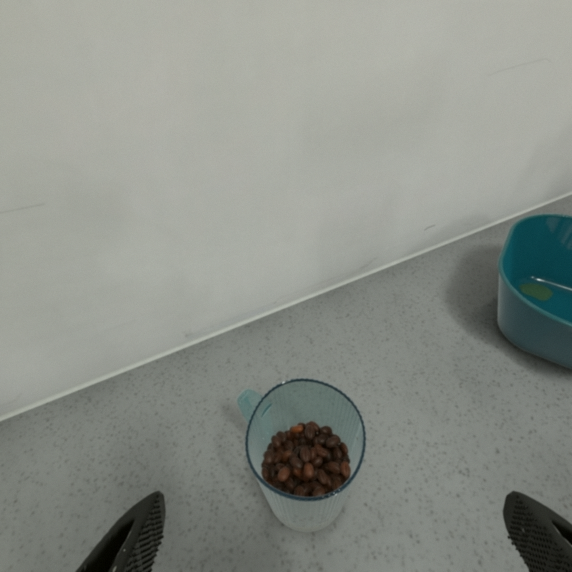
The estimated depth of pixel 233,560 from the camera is 28 centimetres.
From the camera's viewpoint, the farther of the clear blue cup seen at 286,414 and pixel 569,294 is pixel 569,294.
